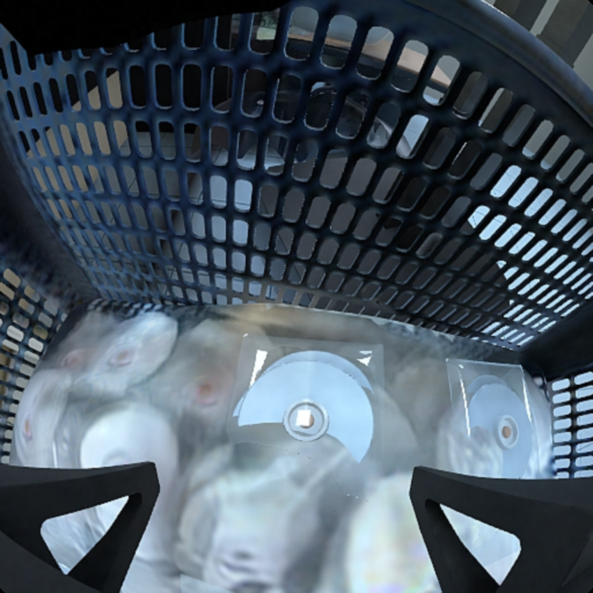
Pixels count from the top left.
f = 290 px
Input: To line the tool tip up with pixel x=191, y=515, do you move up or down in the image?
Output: down
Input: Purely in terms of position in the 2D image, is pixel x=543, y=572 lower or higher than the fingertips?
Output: lower
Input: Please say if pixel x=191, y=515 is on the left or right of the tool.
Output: left
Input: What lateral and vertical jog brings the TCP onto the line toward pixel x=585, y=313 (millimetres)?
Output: right 247 millimeters and up 58 millimeters
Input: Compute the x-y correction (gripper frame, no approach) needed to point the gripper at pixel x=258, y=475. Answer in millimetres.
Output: left 13 millimeters and down 15 millimeters
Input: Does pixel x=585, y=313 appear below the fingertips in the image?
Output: no
